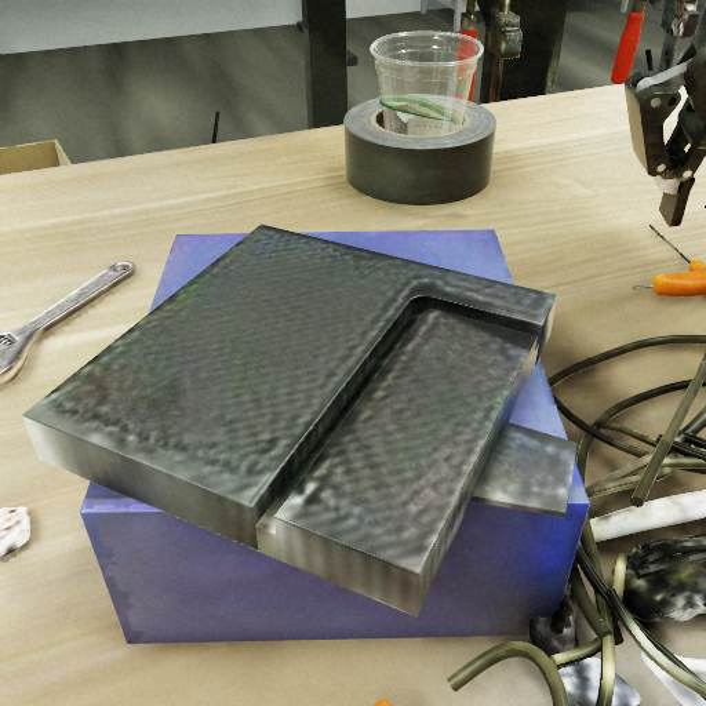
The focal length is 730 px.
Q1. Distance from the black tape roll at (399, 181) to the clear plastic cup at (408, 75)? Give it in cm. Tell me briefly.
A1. Looks like 7.9 cm.

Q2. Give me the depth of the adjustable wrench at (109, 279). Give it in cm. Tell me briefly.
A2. Maybe 50.1 cm.

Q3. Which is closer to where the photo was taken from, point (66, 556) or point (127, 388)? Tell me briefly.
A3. Closer: point (127, 388)

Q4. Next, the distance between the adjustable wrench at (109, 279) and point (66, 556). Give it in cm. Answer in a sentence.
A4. My estimate is 22.7 cm.

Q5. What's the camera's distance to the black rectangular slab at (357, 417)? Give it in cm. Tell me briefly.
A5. About 24.7 cm from the camera.

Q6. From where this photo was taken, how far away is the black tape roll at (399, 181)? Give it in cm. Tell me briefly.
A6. Somewhere near 58.5 cm.

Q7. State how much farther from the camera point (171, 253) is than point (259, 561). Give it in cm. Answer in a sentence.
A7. I'd say 11.4 cm.

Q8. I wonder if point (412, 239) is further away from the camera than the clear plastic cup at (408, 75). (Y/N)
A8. N

